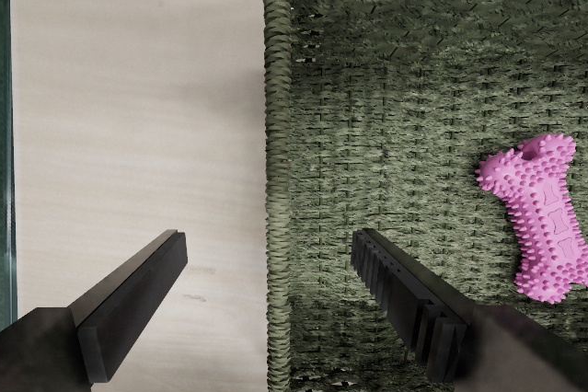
Starting from the current fingertip position, how should the arm move in the gripper frame to reach point x=213, y=120? Round it. 4 cm to the left, 5 cm up and 15 cm forward
Are my finger tips less than 33 cm off from point x=137, y=206? yep
Give the straight-line distance between point x=587, y=263 and the tool tip. Round it. 25 cm
